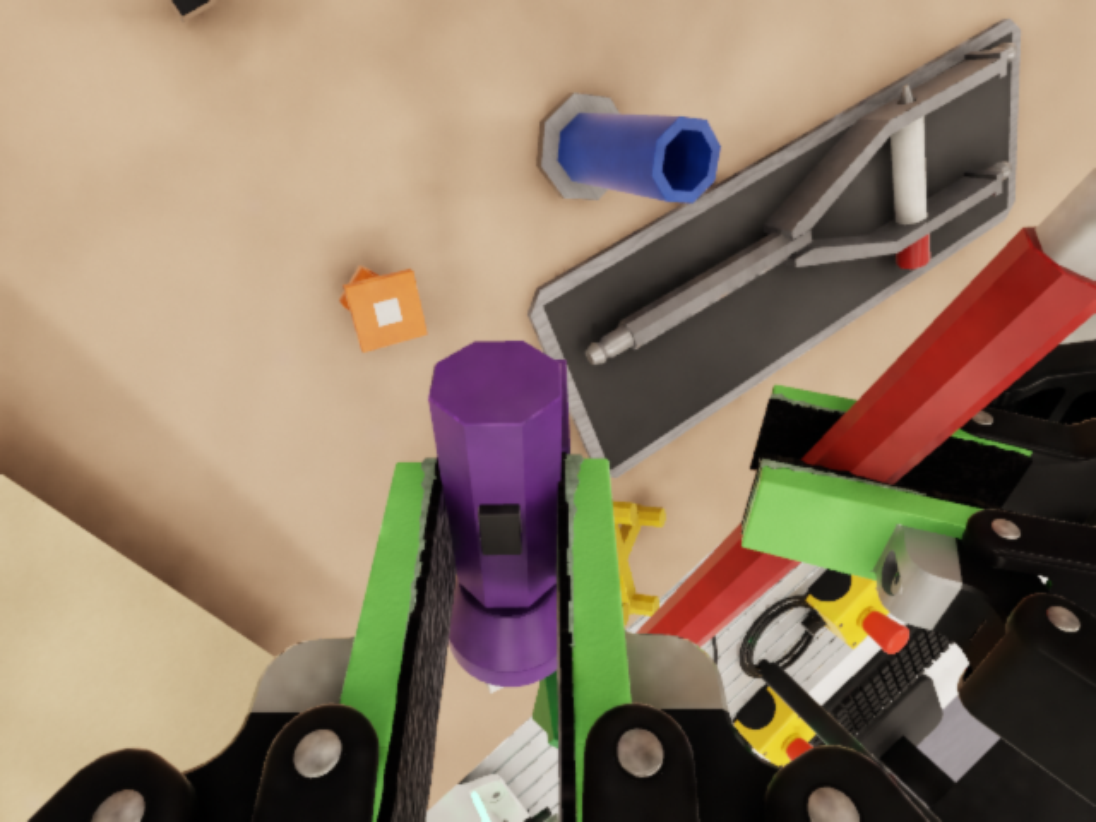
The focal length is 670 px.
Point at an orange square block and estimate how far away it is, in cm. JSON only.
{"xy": [375, 310], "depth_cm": 27.4}
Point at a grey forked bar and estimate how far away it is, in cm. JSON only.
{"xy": [798, 221], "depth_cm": 36.4}
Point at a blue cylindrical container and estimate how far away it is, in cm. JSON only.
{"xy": [651, 166], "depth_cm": 24.8}
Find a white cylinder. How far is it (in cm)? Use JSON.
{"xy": [911, 182], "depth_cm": 39.7}
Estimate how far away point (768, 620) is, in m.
0.79
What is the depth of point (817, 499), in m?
0.14
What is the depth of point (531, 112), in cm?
30.5
